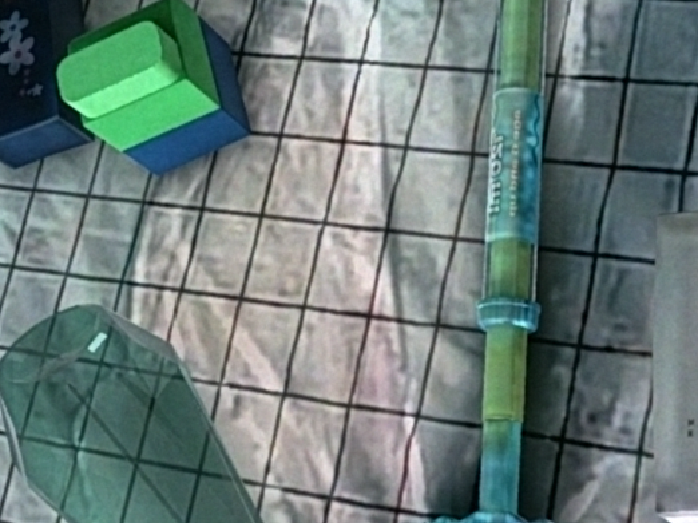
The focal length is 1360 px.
viewer distance to the green blue block at [165, 88] - 70.5 cm
Euclidean distance the point at [47, 100] to the green blue block at [165, 88] - 10.8 cm
more remote of the point at [47, 100] and the point at [661, 257] - the point at [47, 100]
